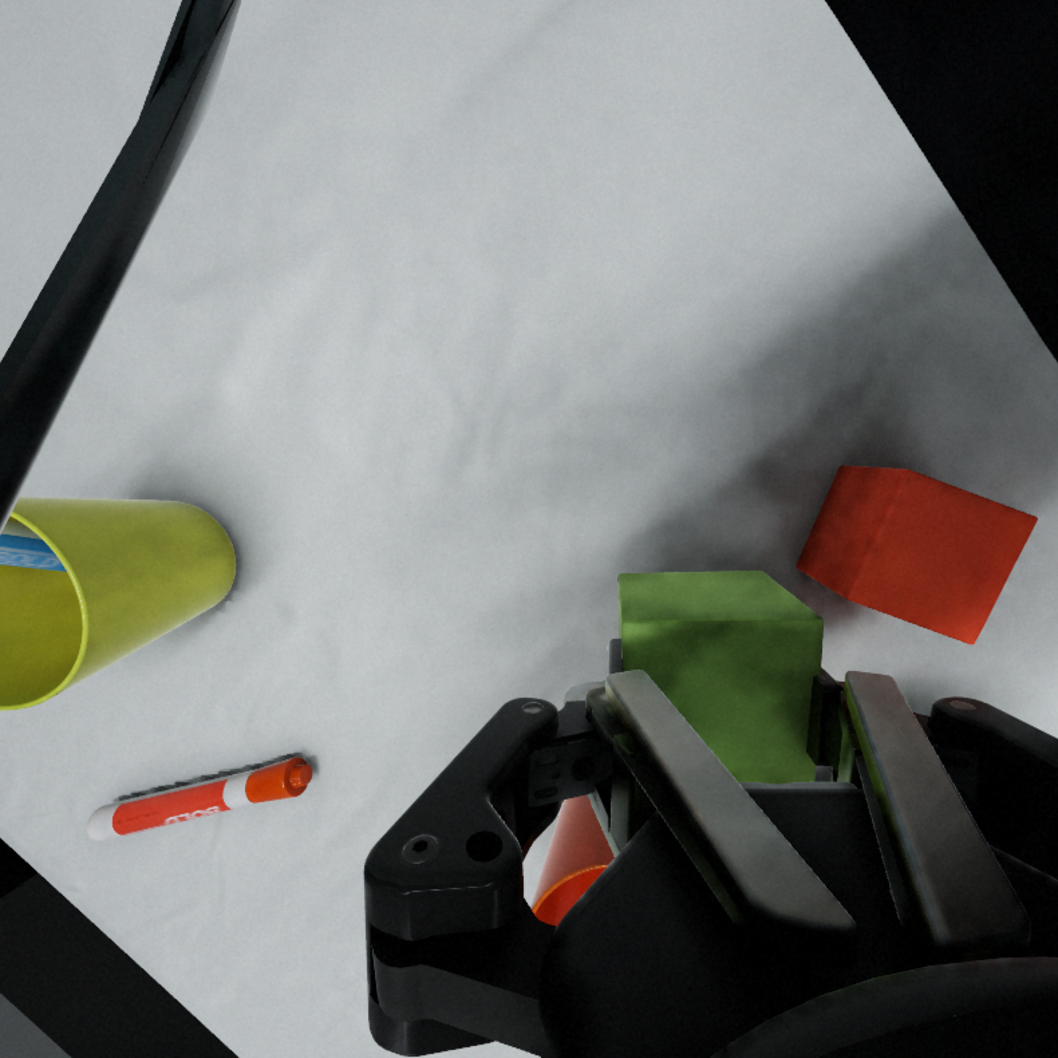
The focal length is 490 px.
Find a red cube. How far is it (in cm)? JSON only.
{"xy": [942, 551], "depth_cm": 18.4}
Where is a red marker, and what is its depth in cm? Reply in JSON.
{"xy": [189, 806], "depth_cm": 25.4}
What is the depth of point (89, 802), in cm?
27.7
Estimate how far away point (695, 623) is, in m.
0.13
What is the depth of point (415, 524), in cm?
24.4
